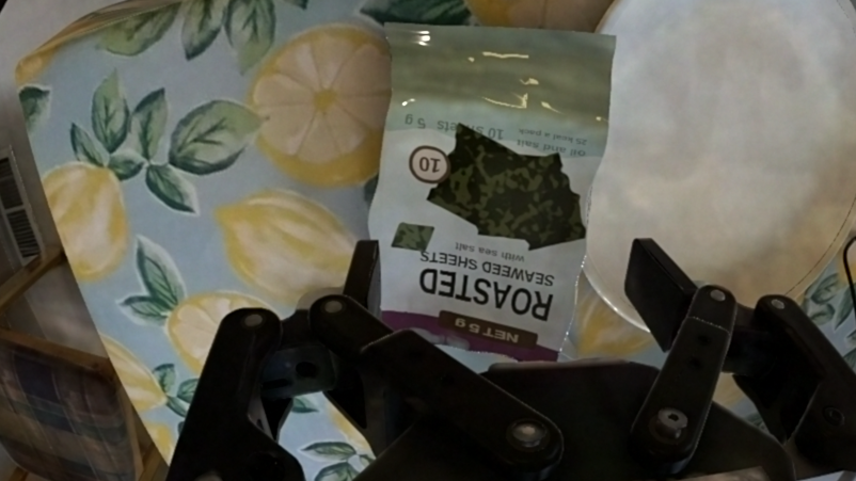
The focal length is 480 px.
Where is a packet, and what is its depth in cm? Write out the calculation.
Location: (507, 172)
Endpoints: (377, 182), (591, 200)
Span in the image = √((591 − 377)² + (200 − 182)²) = 215 px
Real span ≈ 8.0 cm
Depth = focal length × real span ÷ span in the image = 480 × 8.0 ÷ 215 = 17.9 cm
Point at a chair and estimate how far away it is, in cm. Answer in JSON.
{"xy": [34, 413], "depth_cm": 68.9}
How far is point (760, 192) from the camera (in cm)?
22.8
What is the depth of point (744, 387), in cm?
10.7
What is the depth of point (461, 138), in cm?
16.9
